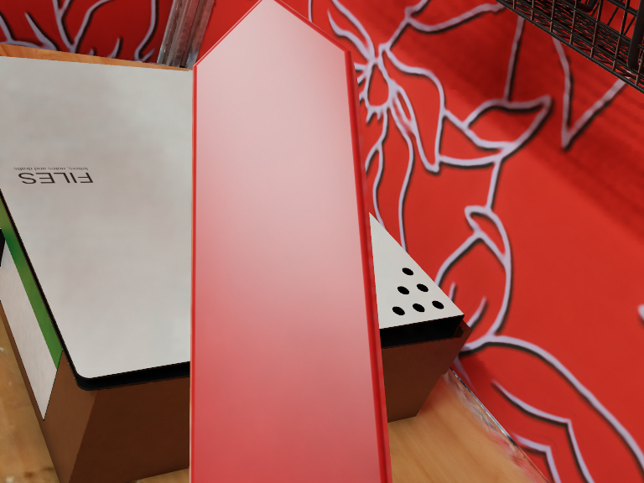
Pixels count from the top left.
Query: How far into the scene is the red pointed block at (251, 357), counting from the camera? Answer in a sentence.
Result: The red pointed block at (251, 357) lies at roughly 95 mm from the camera.
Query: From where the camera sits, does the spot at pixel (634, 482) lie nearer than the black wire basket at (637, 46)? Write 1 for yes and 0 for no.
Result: 0
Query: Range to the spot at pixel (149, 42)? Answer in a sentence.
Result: The camera sees the spot at pixel (149, 42) at a depth of 896 mm.
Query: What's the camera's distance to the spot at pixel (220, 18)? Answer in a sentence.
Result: From where the picture was taken, the spot at pixel (220, 18) is about 860 mm away.
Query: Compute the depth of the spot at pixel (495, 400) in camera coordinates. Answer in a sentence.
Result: The distance from the camera to the spot at pixel (495, 400) comes out to 563 mm.
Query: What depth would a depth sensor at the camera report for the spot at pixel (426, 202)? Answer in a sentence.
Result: Looking through the camera, the spot at pixel (426, 202) is about 613 mm away.
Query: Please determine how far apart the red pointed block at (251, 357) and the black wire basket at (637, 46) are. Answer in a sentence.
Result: The distance separating the red pointed block at (251, 357) and the black wire basket at (637, 46) is roughly 268 mm.
